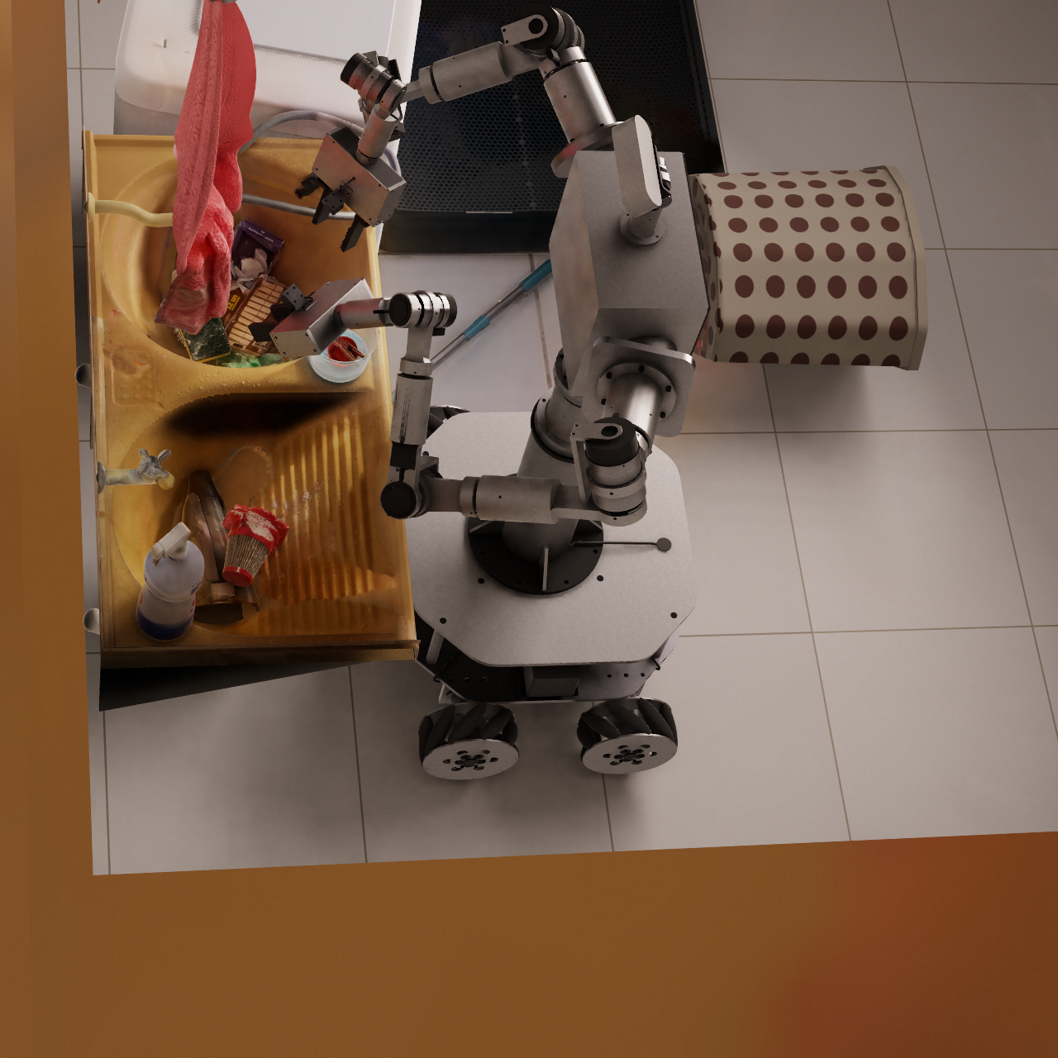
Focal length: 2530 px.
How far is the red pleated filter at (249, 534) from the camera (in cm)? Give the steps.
Actual size ≈ 11.4 cm
Edge pixels: (223, 568), (268, 511)
Size in pixels = √((268 - 223)² + (568 - 511)²) = 73 px
Depth = focal length · actual size / size in pixels = 2530 · 11.4 / 73 = 395.1 cm
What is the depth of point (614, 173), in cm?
383.6
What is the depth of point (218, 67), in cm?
345.4
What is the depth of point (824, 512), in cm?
512.5
